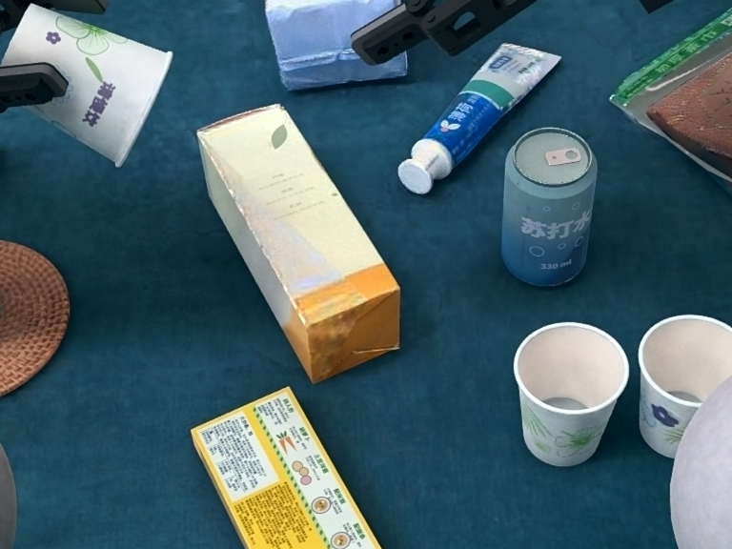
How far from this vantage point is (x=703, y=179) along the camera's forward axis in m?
1.062

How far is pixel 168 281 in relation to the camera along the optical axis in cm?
101.5

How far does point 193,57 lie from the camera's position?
1175mm

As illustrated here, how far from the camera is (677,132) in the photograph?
3.537 ft

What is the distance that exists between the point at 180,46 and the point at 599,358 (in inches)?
20.22

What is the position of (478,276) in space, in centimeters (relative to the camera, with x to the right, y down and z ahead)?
(8.6, 0.2, 100.8)

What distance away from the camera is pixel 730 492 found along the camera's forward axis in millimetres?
455

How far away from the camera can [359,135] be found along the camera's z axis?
110.7 centimetres

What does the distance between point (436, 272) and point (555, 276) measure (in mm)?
92

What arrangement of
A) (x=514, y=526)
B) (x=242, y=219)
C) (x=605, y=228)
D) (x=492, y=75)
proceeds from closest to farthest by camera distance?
(x=514, y=526) → (x=242, y=219) → (x=605, y=228) → (x=492, y=75)

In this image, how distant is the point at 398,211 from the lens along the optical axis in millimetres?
1052

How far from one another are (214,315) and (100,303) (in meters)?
0.090

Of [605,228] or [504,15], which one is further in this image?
[605,228]

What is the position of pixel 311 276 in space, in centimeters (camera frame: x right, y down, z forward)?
(-3.8, 0.2, 92.3)

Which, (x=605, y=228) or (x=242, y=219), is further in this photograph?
(x=605, y=228)

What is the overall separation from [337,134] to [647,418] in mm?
376

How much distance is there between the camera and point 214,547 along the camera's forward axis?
872mm

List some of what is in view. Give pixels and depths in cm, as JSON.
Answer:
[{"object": "blue can", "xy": [549, 204], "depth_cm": 91.9}, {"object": "white paper cup", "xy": [122, 75], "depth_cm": 72.4}, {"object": "yellow flat box", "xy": [275, 466], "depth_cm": 88.5}]
